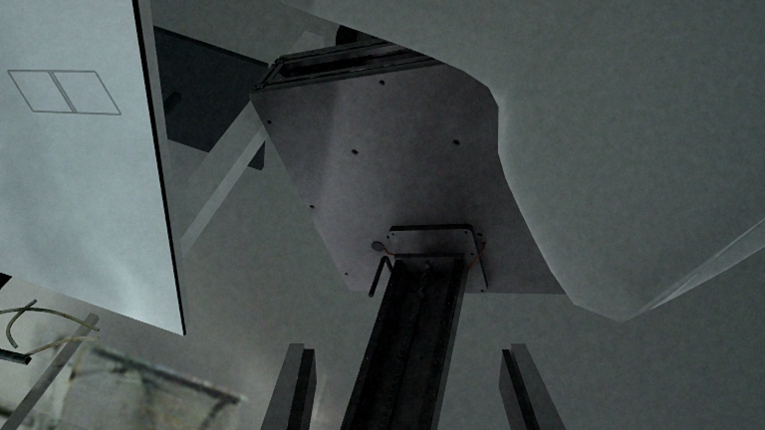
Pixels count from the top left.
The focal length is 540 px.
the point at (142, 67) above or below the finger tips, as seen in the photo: above
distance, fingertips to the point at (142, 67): 43.1cm
